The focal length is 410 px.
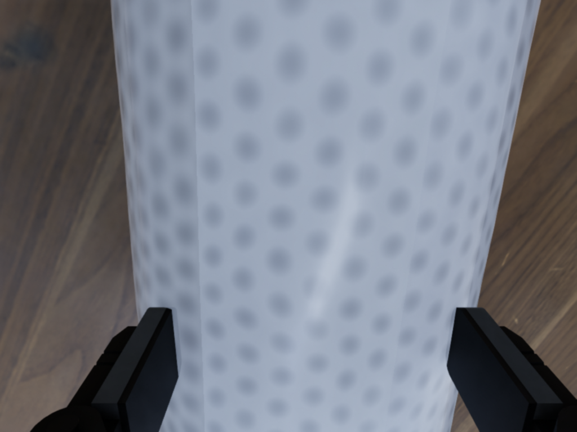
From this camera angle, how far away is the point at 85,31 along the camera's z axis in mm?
179

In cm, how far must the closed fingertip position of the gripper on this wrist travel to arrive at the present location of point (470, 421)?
23.0

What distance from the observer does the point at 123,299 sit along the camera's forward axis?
223mm

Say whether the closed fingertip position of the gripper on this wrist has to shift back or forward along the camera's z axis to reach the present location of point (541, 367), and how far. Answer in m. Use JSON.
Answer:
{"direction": "back", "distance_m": 0.026}

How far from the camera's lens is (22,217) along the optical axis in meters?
0.20

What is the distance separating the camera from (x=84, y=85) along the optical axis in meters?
0.19

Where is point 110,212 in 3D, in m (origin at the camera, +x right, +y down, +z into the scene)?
(-0.090, -0.002, 0.206)

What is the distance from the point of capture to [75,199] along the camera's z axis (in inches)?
7.96

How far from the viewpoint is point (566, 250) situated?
0.25 m

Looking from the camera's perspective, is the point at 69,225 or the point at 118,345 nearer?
the point at 118,345

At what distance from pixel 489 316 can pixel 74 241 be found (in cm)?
19.3

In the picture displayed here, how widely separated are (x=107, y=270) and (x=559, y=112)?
25.6 cm

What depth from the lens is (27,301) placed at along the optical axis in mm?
217

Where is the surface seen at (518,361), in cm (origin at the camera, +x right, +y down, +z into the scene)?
(5.1, 3.2, 8.9)

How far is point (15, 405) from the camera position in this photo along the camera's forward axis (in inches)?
9.30

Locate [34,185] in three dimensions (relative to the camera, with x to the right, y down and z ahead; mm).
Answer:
(-124, -15, 198)

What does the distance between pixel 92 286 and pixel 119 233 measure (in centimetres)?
3.5

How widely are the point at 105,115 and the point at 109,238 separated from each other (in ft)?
0.21

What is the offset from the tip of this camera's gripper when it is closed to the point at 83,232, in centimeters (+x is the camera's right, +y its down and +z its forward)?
(-11.3, -2.5, 8.8)

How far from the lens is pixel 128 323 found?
0.23 m

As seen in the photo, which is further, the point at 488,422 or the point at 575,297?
the point at 575,297

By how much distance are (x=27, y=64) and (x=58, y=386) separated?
6.92 inches

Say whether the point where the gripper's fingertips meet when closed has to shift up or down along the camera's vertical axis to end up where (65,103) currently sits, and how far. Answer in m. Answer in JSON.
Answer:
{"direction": "up", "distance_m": 0.085}

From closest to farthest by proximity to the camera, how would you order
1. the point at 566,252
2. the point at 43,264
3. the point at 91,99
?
1. the point at 91,99
2. the point at 43,264
3. the point at 566,252

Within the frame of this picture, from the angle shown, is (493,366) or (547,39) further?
(547,39)

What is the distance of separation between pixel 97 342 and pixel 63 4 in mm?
172

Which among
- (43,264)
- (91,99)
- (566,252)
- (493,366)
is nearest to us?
(493,366)
